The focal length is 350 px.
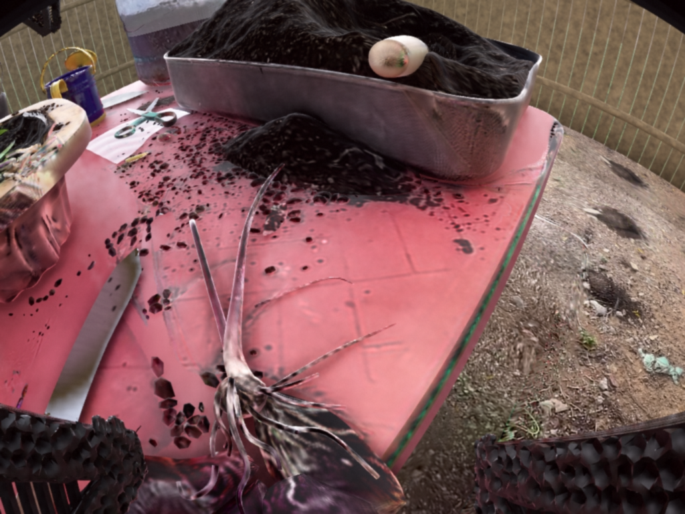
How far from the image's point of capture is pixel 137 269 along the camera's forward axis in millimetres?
223

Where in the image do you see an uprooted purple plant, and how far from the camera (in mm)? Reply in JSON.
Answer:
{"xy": [354, 474], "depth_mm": 132}

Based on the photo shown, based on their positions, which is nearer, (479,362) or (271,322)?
(271,322)

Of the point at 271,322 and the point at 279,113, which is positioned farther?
the point at 279,113

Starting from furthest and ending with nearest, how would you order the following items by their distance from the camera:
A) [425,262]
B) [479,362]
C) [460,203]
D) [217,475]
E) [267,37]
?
[479,362], [267,37], [460,203], [425,262], [217,475]

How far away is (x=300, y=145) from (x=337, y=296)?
158 millimetres

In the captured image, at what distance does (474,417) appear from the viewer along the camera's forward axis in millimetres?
815

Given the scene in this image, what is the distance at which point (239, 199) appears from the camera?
0.283 m

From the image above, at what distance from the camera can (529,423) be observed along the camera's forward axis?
78.7 centimetres

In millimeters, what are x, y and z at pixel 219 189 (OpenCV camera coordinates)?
(-107, -59, 294)

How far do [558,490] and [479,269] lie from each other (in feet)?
0.642

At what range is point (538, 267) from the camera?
119.0cm

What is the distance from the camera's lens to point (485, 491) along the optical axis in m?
0.067

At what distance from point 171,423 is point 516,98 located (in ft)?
1.057

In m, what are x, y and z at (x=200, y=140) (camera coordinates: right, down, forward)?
(-0.162, -0.133, 0.367)

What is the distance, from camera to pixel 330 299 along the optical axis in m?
0.210

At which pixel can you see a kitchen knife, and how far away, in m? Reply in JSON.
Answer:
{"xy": [77, 361], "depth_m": 0.167}

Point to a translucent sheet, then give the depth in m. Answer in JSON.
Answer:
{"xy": [105, 140], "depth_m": 0.392}

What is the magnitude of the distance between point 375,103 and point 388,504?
0.910 ft

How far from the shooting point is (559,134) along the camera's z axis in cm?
39.7
